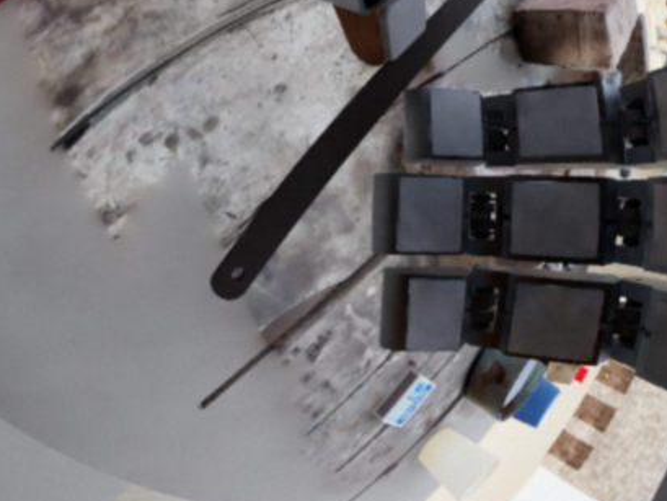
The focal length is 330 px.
how far away is the black flat blade at (271, 217) from the brick at (547, 35) -> 0.330 m
Estimate how far from the lens the surface at (312, 180) is. -> 0.108 m
Give me the range from the camera to the black flat blade at (271, 217). -> 0.104 m
What depth does the camera see the matchbox at (401, 410) at? -> 0.338 m
From this vantage point, how far off is the brick at (547, 35)? -> 0.232 m
